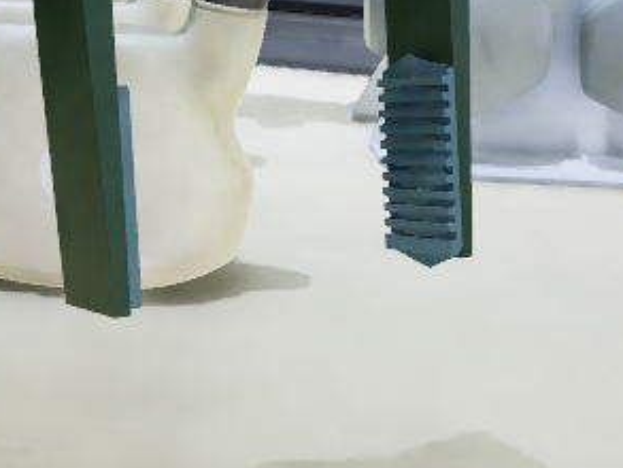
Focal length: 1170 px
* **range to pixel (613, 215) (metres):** 0.64
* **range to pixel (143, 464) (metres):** 0.34
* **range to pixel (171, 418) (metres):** 0.37
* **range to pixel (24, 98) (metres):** 0.45
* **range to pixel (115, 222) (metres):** 0.23
